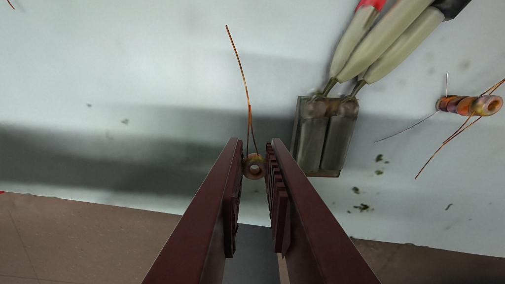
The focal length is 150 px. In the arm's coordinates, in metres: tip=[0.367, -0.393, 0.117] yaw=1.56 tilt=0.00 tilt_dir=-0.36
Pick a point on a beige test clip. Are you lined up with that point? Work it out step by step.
Beige test clip: at (354, 59)
Going straight down, the gripper lands at: (253, 131)
Gap right in the image ≈ 0.057 m
Gap up in the image ≈ 0.051 m
Image right, in the arm's axes = (cos(yaw), sin(yaw)) = (cos(1.56), sin(1.56)) = (0.011, 1.000)
Image up, in the arm's axes = (-sin(yaw), cos(yaw)) = (-1.000, 0.011)
Move = gap right × image right + gap up × image up = 0.057 × (0.011, 1.000) + 0.051 × (-1.000, 0.011) = (-0.050, 0.058) m
Target = tip + move = (0.367, -0.393) + (-0.050, 0.058) = (0.317, -0.335) m
Length of the move = √((-0.050)² + 0.058²) = 0.077 m
Lined up (within 0.02 m)? 0.077 ≥ 0.02, so no
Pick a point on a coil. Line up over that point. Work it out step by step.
Coil: at (452, 107)
Going straight down, the gripper lands at: (253, 131)
Gap right in the image ≈ 0.141 m
Gap up in the image ≈ 0.024 m
Image right, in the arm's axes = (cos(yaw), sin(yaw)) = (cos(1.56), sin(1.56)) = (0.011, 1.000)
Image up, in the arm's axes = (-sin(yaw), cos(yaw)) = (-1.000, 0.011)
Move = gap right × image right + gap up × image up = 0.141 × (0.011, 1.000) + 0.024 × (-1.000, 0.011) = (-0.022, 0.141) m
Target = tip + move = (0.367, -0.393) + (-0.022, 0.141) = (0.345, -0.252) m
Length of the move = √((-0.022)² + 0.141²) = 0.143 m
Lined up to begin with (within 0.02 m)? 0.143 ≥ 0.02, so no
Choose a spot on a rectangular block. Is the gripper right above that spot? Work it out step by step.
Rectangular block: at (320, 143)
Going straight down, the gripper lands at: (253, 131)
Gap right in the image ≈ 0.049 m
Gap up in the image ≈ -0.004 m
Image right, in the arm's axes = (cos(yaw), sin(yaw)) = (cos(1.56), sin(1.56)) = (0.011, 1.000)
Image up, in the arm's axes = (-sin(yaw), cos(yaw)) = (-1.000, 0.011)
Move = gap right × image right + gap up × image up = 0.049 × (0.011, 1.000) + (-0.004) × (-1.000, 0.011) = (0.005, 0.049) m
Target = tip + move = (0.367, -0.393) + (0.005, 0.049) = (0.372, -0.344) m
Length of the move = √(0.005² + 0.049²) = 0.049 m
Lined up (within 0.02 m)? 0.049 ≥ 0.02, so no
